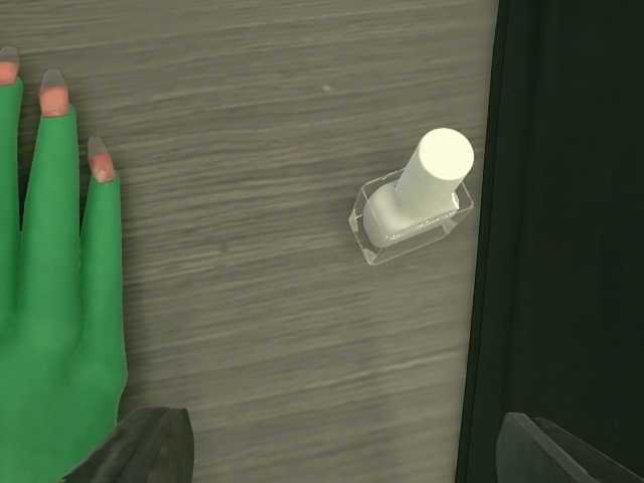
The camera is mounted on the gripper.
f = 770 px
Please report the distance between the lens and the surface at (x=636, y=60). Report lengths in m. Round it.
Roughly 0.30 m from the viewpoint.
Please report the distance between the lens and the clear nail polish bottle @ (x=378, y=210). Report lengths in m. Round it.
About 0.24 m from the camera.
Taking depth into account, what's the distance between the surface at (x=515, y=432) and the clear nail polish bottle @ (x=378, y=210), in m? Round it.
0.13 m
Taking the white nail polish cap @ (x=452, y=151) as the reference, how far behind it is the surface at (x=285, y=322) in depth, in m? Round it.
0.04 m behind.
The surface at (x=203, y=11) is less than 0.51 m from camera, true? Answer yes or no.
Yes.
